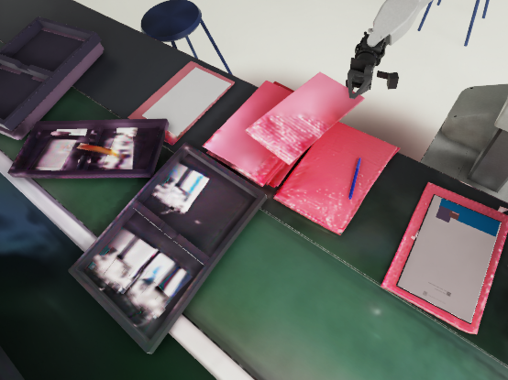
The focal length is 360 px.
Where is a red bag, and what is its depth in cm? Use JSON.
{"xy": [329, 194], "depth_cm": 90.0}
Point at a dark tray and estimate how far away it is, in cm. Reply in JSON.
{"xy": [215, 209], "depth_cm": 91.5}
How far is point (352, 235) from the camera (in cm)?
85.0
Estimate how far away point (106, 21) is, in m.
1.40
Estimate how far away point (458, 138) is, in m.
1.52
